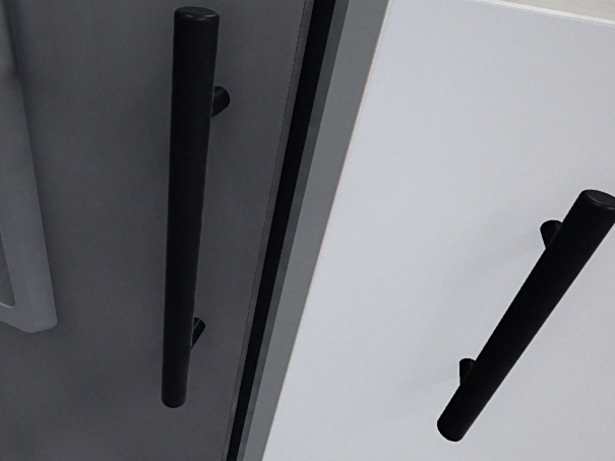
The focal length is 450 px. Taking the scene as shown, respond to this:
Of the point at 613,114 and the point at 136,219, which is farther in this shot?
the point at 136,219

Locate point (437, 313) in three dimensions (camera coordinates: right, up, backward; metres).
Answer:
(0.057, -0.037, -0.218)

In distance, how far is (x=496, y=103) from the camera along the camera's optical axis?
163 mm

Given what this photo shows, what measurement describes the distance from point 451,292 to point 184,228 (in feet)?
0.407

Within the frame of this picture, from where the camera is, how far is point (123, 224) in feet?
0.612

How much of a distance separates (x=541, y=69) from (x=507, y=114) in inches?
0.66

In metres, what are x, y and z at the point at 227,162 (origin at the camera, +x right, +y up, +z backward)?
(-0.029, 0.024, -0.157)

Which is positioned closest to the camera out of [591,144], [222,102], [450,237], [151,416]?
[222,102]

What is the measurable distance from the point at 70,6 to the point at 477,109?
14.5 cm

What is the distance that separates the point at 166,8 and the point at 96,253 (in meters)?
0.119

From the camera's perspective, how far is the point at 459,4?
149mm

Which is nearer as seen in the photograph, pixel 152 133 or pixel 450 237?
pixel 152 133

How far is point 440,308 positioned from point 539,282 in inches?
2.10

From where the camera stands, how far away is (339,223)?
0.205 m

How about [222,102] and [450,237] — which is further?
[450,237]

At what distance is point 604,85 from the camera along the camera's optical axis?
0.502 feet

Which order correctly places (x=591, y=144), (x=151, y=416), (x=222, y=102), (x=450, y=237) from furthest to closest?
(x=151, y=416) → (x=450, y=237) → (x=591, y=144) → (x=222, y=102)

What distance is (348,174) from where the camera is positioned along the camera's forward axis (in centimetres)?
19.1

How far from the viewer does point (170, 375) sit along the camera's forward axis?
0.622 feet

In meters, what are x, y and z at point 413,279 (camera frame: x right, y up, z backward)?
(0.045, -0.021, -0.211)

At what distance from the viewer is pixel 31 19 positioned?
0.145 meters

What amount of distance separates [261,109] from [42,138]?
0.328 ft

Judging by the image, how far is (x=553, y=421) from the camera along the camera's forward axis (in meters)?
0.234
